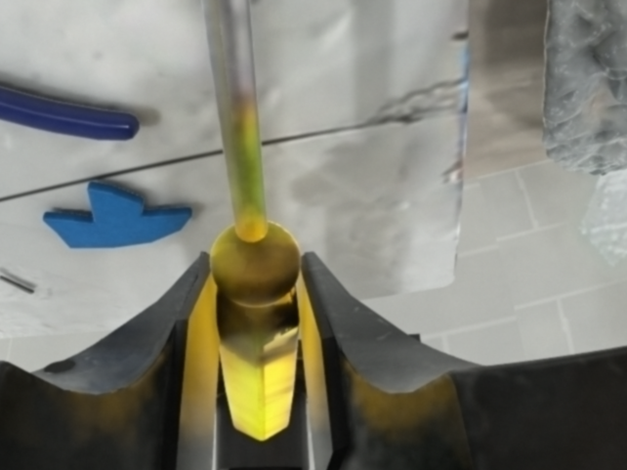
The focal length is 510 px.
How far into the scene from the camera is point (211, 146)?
0.146 meters

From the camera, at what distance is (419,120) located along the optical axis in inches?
5.64

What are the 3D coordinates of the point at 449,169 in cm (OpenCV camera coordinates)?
(4.5, -2.1, 16.4)

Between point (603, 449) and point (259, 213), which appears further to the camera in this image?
point (259, 213)

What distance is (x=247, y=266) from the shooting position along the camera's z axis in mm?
114

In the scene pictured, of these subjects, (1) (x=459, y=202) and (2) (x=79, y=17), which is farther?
(1) (x=459, y=202)

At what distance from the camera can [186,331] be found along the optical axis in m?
0.088

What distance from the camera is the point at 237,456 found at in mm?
295

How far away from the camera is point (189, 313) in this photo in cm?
9.2

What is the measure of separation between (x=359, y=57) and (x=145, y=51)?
0.053 m

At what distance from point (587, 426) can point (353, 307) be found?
0.229 ft

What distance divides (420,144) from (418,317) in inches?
20.04

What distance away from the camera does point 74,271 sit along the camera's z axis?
20.6 centimetres

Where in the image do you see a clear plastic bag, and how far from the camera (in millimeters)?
(614, 46), 307 millimeters

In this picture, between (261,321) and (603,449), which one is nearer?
(603,449)

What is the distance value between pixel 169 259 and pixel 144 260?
0.011 meters

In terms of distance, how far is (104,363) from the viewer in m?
0.072

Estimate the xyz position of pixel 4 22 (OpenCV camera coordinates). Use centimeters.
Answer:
(-7.3, -5.0, 10.0)
